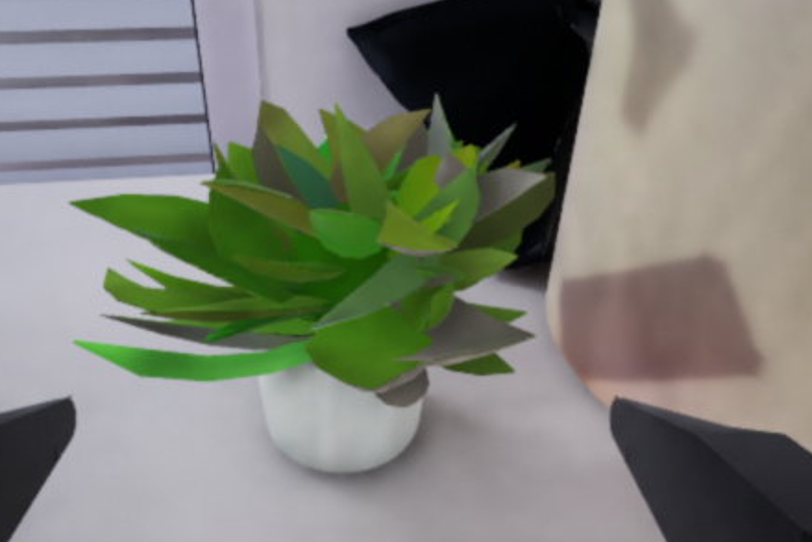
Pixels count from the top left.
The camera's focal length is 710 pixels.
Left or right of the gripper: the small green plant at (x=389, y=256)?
right
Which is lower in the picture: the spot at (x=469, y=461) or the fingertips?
The spot at (x=469, y=461).
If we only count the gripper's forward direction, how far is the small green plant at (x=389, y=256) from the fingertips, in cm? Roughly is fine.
3
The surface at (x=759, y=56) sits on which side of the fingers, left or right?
right
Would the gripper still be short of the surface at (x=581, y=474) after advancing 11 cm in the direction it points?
No.
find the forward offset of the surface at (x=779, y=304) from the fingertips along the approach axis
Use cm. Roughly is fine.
4
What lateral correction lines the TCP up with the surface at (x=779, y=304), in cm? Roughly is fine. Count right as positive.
11
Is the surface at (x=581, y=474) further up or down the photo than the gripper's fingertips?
Down.
